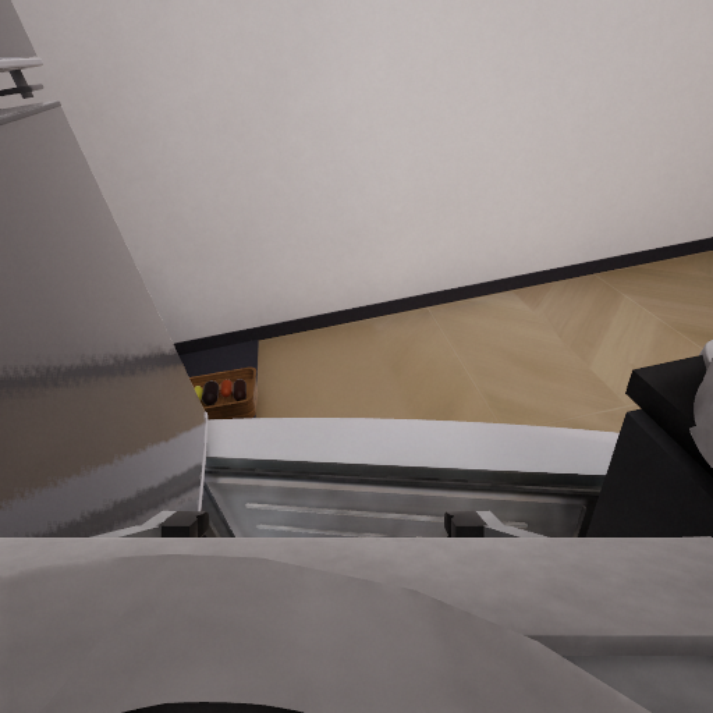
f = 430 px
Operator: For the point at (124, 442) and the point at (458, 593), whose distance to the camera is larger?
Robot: the point at (124, 442)
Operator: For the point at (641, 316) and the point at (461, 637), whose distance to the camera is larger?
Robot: the point at (641, 316)
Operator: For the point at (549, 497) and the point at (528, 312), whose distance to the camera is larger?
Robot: the point at (528, 312)
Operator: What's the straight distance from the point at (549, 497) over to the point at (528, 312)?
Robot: around 150.4 centimeters
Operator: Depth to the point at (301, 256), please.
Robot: around 175.6 centimeters
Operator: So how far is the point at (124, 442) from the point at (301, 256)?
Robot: around 150.2 centimeters
